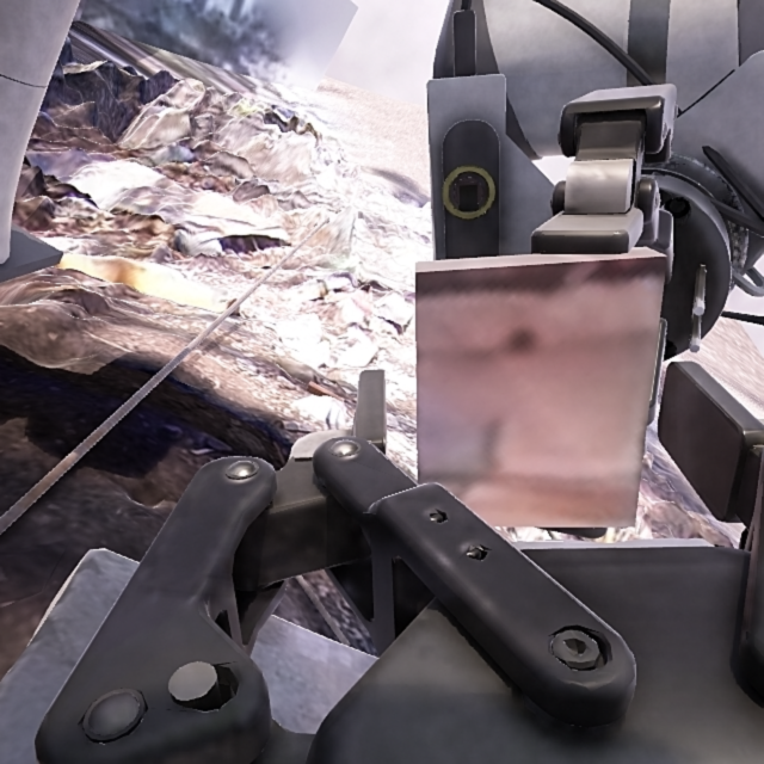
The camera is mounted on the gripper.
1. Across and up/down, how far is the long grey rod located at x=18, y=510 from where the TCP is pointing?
28.7 cm to the left and 19.6 cm down to line up with the long grey rod located at x=18, y=510.
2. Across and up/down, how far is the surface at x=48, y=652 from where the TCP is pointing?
15.9 cm to the left and 12.0 cm down to line up with the surface at x=48, y=652.
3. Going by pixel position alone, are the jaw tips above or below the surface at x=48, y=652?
In the frame, the jaw tips are above the surface at x=48, y=652.
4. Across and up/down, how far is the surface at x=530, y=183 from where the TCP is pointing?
3.2 cm to the right and 2.8 cm up to line up with the surface at x=530, y=183.
